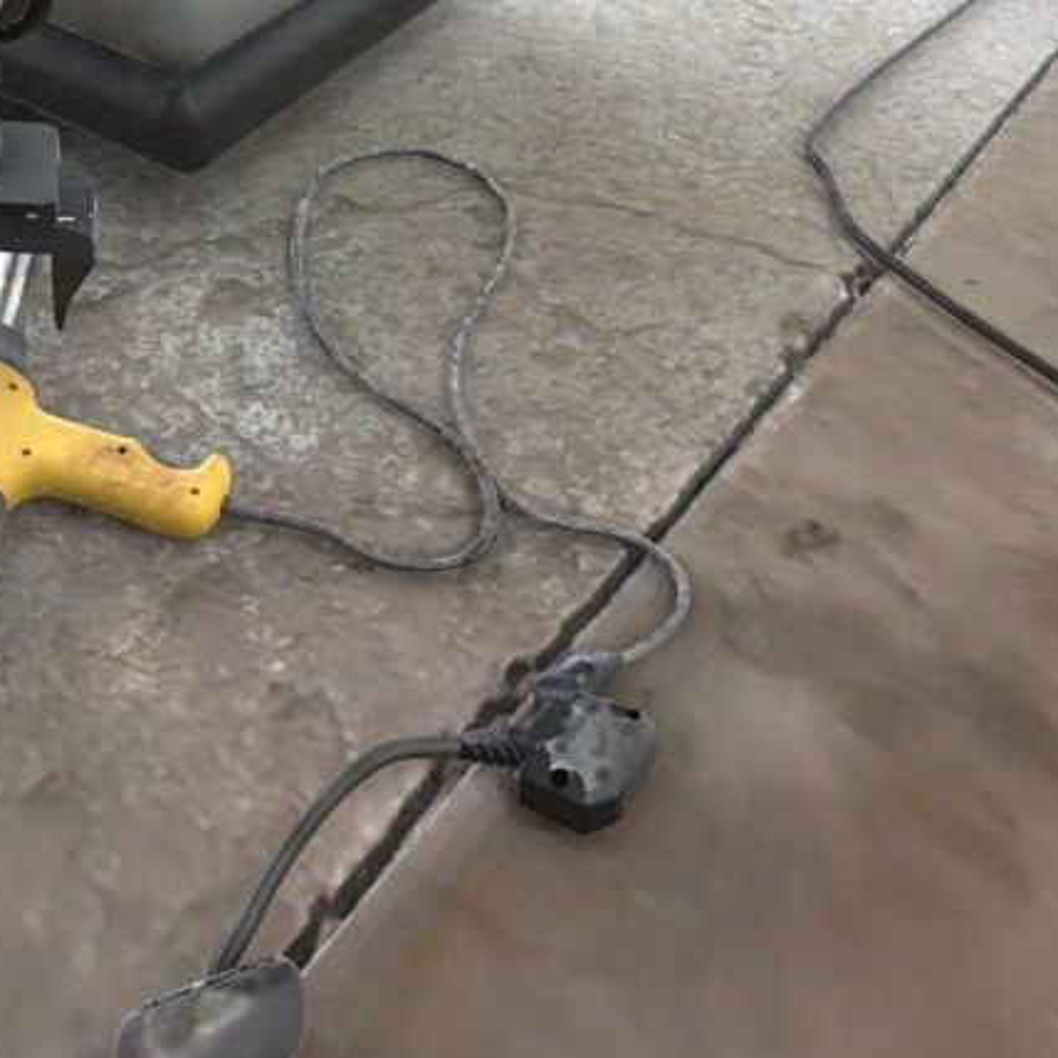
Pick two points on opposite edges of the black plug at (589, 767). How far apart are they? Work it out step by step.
Actual size ≈ 7.2 cm
Opposite edges: (534, 699), (625, 812)
Size in pixels = √((625 - 534)² + (812 - 699)²) = 145 px
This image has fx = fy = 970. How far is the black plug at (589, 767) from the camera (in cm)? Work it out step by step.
Depth = focal length × actual size / size in pixels = 970 × 7.2 / 145 = 48.2 cm
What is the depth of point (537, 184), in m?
0.805
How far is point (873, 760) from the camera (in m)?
0.491
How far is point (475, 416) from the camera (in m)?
0.628
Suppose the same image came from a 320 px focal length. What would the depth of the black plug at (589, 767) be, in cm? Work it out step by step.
Depth = focal length × actual size / size in pixels = 320 × 7.2 / 145 = 15.9 cm
